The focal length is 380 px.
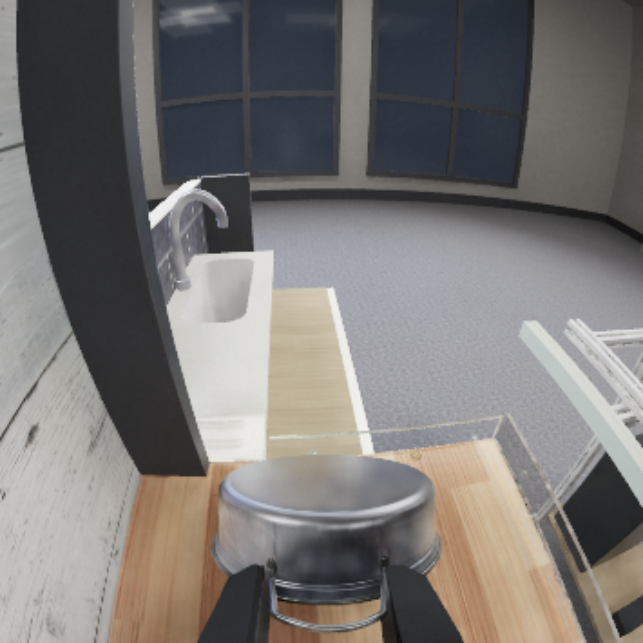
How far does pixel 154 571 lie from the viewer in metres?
0.161

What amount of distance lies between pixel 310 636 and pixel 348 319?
1394 millimetres

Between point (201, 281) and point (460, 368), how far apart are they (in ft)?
3.382

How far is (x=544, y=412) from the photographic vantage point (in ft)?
3.465

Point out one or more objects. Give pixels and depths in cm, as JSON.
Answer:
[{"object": "silver metal pot", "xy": [303, 513], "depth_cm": 10.5}]

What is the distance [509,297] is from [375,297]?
701 mm

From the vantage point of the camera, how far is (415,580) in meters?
0.087

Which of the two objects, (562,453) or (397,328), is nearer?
(562,453)

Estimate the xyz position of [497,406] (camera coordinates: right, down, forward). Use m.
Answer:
(0.563, 0.270, 1.089)

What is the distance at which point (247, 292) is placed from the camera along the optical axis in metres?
0.548

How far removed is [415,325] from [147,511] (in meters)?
1.390

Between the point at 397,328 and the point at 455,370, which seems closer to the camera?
the point at 455,370

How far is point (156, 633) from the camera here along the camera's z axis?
130 mm

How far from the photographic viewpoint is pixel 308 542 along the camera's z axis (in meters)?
0.100

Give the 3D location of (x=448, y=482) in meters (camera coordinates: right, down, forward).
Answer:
(0.082, 0.104, 0.218)

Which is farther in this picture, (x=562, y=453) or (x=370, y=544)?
(x=562, y=453)

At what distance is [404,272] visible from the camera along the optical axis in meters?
1.919

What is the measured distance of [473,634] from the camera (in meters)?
0.132
